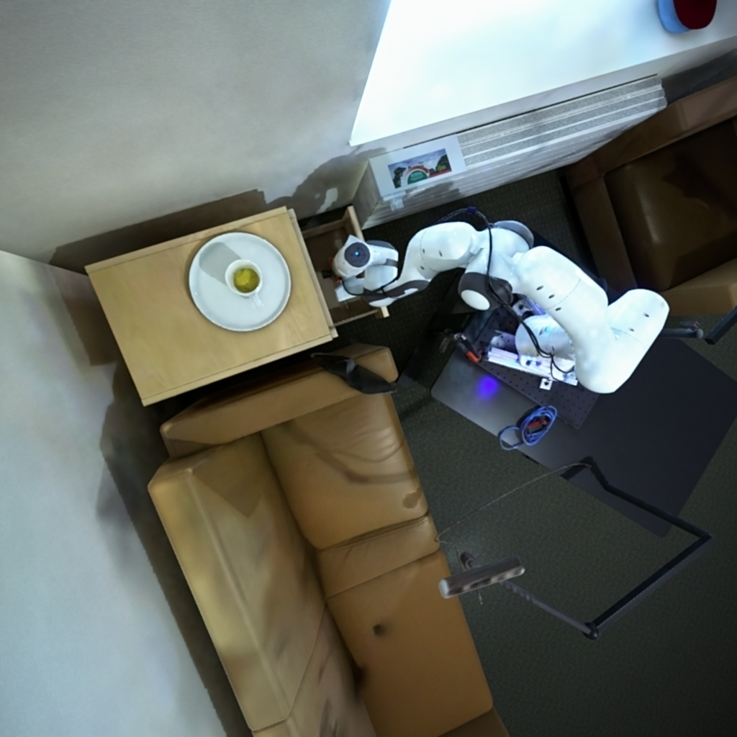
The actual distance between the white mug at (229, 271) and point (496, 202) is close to 1.5 metres.
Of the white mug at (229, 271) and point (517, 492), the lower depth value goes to the white mug at (229, 271).
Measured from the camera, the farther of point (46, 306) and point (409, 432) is point (409, 432).
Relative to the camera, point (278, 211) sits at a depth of 1.2 metres.
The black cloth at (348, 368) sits 1.2 metres from the camera.
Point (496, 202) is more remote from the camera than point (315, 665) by 0.7 metres.
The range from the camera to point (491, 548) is 2.2 metres.
